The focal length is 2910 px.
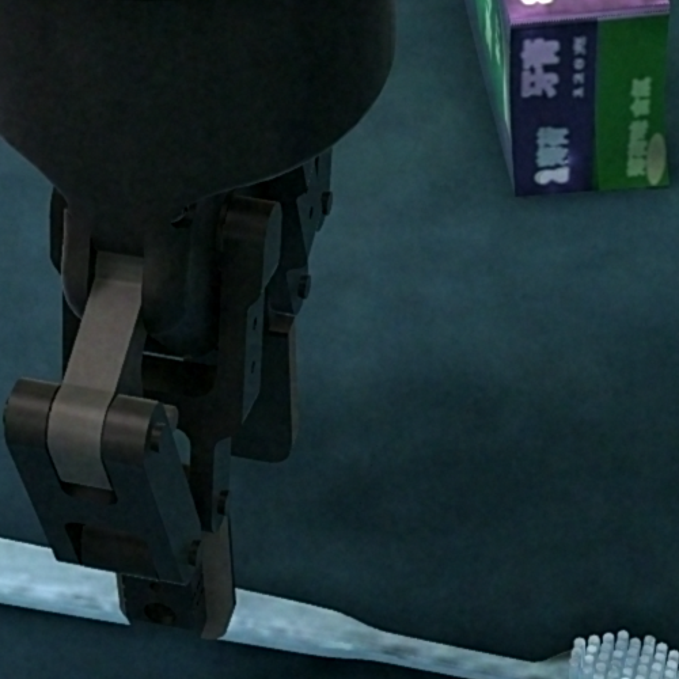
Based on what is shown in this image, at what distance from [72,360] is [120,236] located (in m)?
0.02

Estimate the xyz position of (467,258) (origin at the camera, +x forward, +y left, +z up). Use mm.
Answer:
(688, -30, 19)

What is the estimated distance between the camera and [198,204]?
1.606 feet

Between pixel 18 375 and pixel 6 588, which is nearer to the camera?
pixel 6 588

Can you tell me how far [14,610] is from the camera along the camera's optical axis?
2.027ft

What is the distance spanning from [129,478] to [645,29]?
0.23 metres

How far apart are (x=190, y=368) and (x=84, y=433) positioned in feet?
0.19

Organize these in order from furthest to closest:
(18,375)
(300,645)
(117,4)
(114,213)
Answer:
(18,375), (300,645), (114,213), (117,4)

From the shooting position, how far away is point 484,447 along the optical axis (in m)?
0.65

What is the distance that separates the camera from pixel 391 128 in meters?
0.72

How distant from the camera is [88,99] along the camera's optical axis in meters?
0.46

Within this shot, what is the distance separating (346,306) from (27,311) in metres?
0.07

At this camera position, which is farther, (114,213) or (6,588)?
(6,588)

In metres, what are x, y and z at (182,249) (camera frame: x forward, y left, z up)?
(0.486, 0.026, 0.015)

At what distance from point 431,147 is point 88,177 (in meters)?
0.25

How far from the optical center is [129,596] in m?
0.56

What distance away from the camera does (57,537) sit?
0.52 meters

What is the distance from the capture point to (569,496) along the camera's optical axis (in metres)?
0.64

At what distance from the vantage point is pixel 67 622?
615 millimetres

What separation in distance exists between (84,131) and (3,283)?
0.723ft

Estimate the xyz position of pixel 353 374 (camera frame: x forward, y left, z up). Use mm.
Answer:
(663, -3, -8)

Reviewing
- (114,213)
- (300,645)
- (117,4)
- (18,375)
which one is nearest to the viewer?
(117,4)

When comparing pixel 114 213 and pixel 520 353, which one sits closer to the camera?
pixel 114 213
